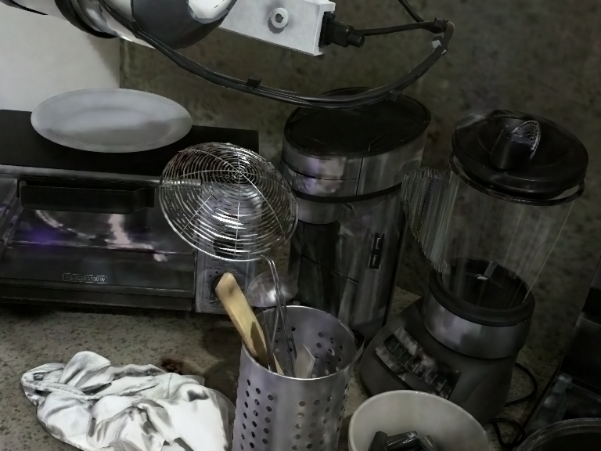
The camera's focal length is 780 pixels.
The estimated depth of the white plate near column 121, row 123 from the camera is 1.127 meters.
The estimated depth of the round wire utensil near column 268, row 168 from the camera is 0.851 meters.
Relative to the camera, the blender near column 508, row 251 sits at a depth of 0.860 meters.
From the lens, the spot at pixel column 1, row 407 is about 0.913 meters away.
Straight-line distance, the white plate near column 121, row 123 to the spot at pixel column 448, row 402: 0.602 meters.
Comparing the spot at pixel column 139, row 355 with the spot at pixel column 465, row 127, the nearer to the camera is the spot at pixel column 465, row 127.
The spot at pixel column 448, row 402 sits 0.888 meters from the camera.
